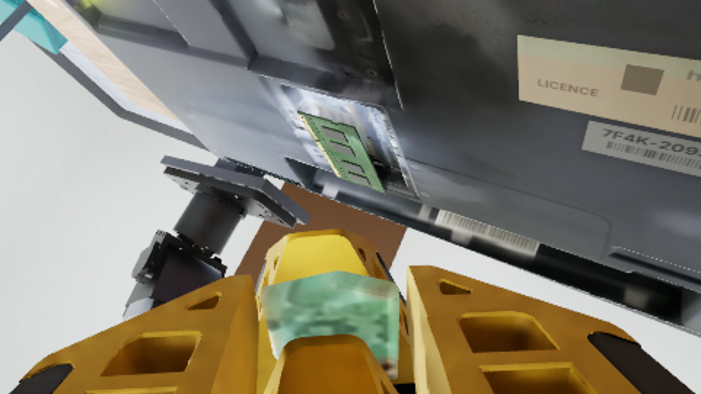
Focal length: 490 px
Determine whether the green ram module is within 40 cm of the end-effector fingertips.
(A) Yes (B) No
A
